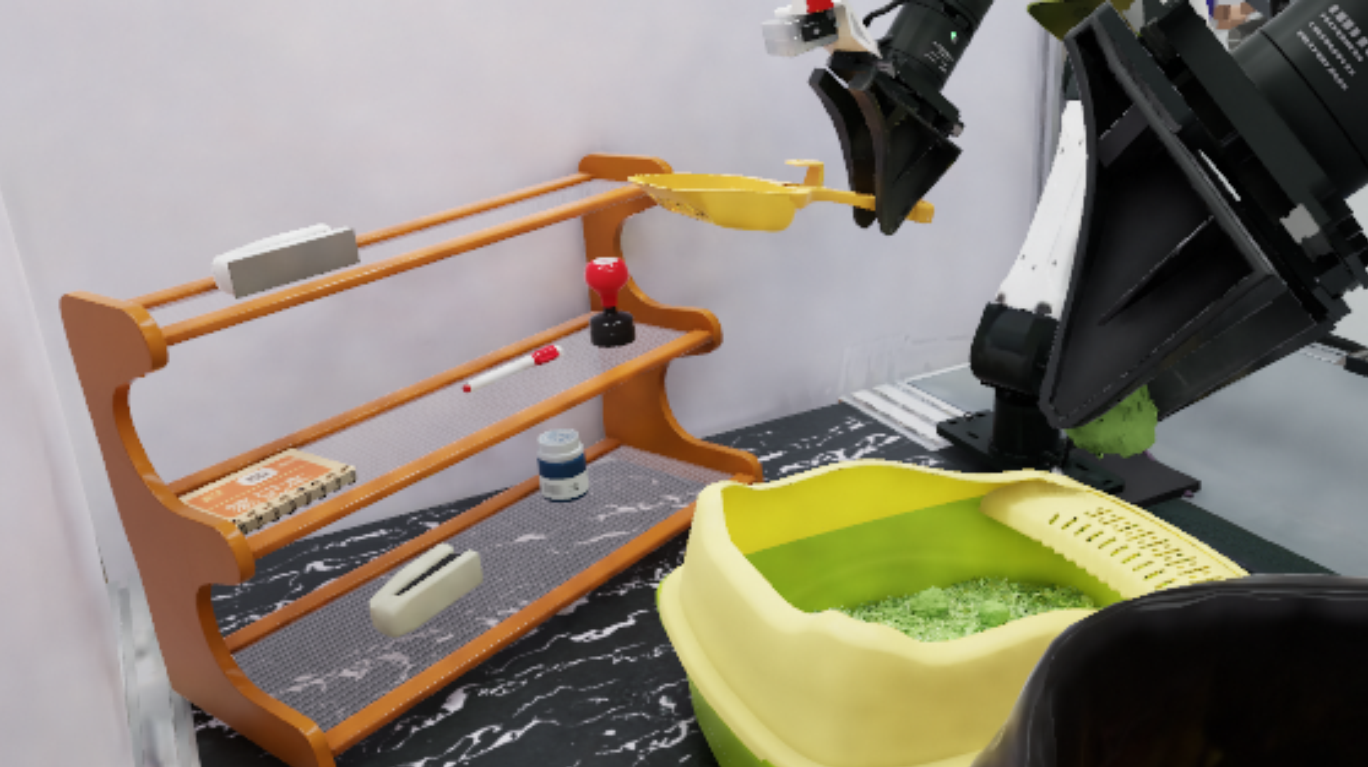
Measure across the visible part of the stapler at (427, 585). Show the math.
Actual size ≈ 9.8 cm
Endpoints: (372, 624), (475, 552)
Size in the image = √((475 − 372)² + (624 − 552)²) = 126 px
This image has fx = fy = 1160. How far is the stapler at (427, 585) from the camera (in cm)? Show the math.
Depth = focal length × actual size ÷ size in the image = 1160 × 9.8 ÷ 126 = 90.2 cm
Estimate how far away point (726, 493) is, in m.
0.791
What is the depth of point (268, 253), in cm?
78.8
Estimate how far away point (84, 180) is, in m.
0.942
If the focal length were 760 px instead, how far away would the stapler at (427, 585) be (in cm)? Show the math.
Depth = focal length × actual size ÷ size in the image = 760 × 9.8 ÷ 126 = 59.1 cm
